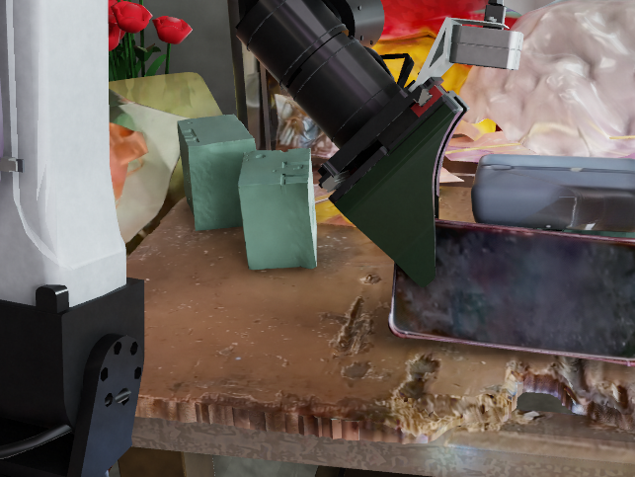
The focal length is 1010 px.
Q1. Please estimate how far the small blue-grey case at (574, 196) lies from the phone at (608, 320). [centimeters]
A1. 8.3 cm

Q2. Estimate how far from the lens the small blue-grey case at (574, 196) is. [centimeters]
A2. 64.7 cm

Q3. Compared with pixel (331, 28), is pixel (300, 132) closer to the camera? Write 1 for yes and 0 for no.
A3. 0

